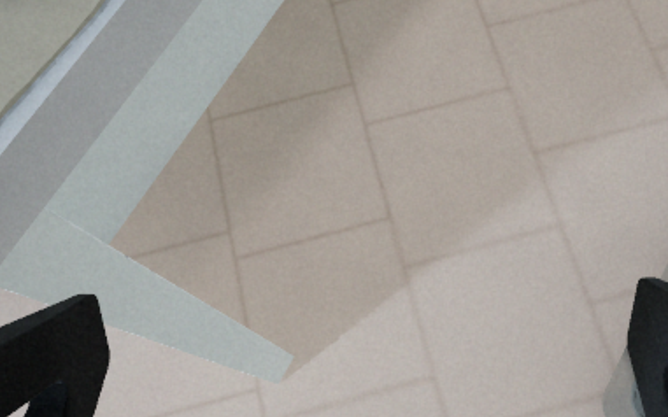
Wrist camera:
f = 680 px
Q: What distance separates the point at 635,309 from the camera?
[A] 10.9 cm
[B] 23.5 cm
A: A
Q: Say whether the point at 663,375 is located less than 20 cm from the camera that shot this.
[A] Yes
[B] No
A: A
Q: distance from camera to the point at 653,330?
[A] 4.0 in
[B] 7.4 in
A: A
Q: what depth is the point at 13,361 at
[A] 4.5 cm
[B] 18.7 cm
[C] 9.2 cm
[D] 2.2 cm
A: C
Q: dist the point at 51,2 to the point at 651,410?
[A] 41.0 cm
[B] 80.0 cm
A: A
